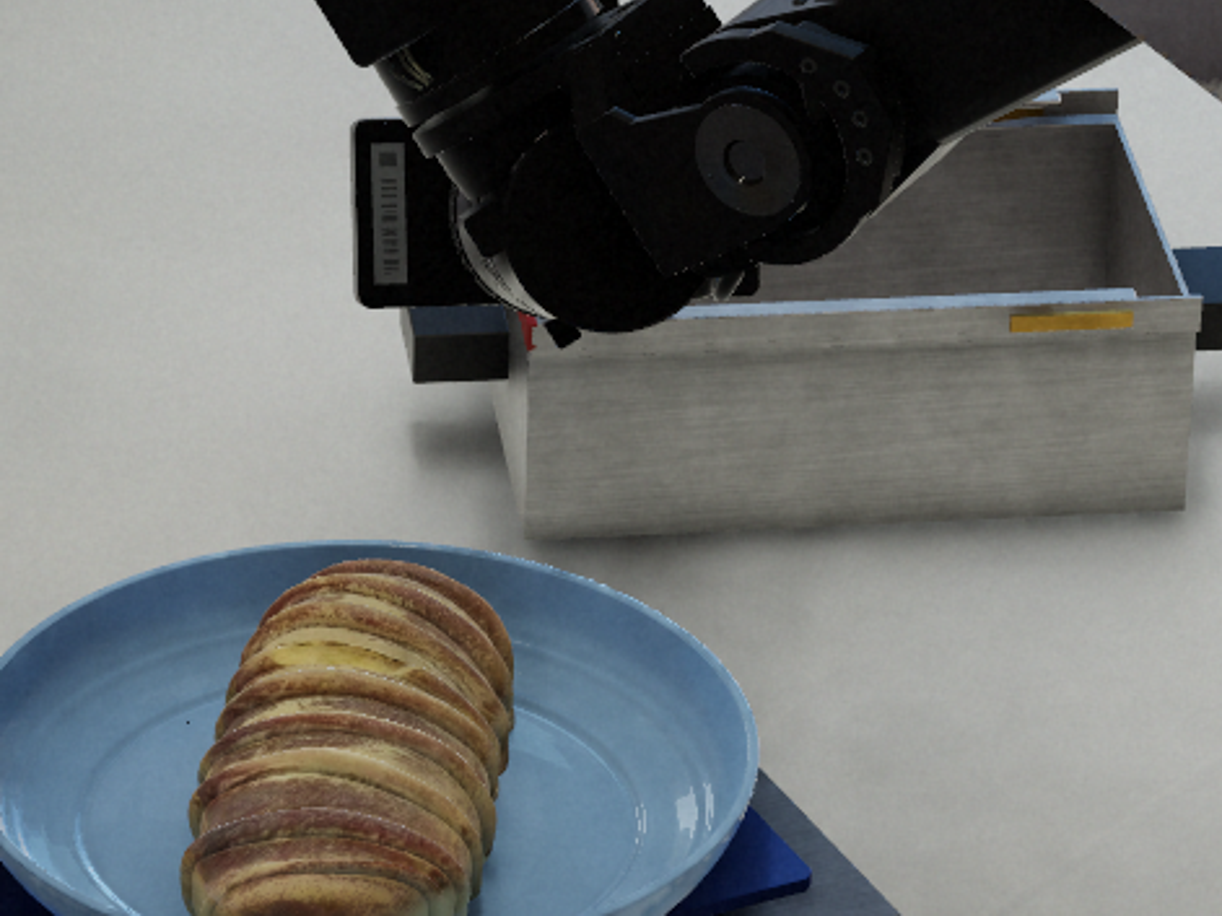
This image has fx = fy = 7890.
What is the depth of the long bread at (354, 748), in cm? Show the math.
Actual size ~ 7.0 cm
Edge pixels: (215, 723), (500, 775)
Apparent size = sqrt((500 - 215)**2 + (775 - 723)**2) = 290 px
Depth = focal length * actual size / apparent size = 7890 * 7.0 / 290 = 190.4 cm
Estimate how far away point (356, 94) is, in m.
2.468
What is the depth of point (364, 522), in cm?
223.4
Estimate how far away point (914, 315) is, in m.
2.209
